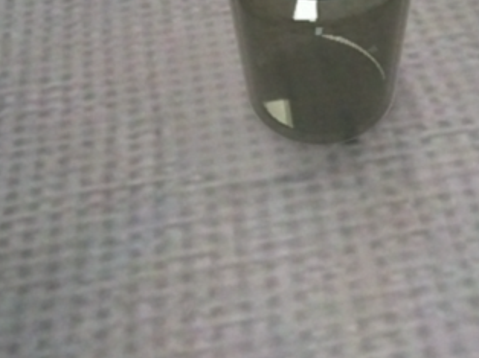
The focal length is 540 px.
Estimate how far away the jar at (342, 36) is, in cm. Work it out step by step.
True span ≈ 6.9 cm
Endpoints: (236, 40), (405, 35)
Span in pixels = √((405 − 236)² + (40 − 35)²) = 169 px
Depth = focal length × true span / span in pixels = 540 × 6.9 / 169 = 22.0 cm
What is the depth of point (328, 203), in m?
0.241
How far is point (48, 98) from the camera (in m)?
0.280
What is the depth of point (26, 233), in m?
0.238
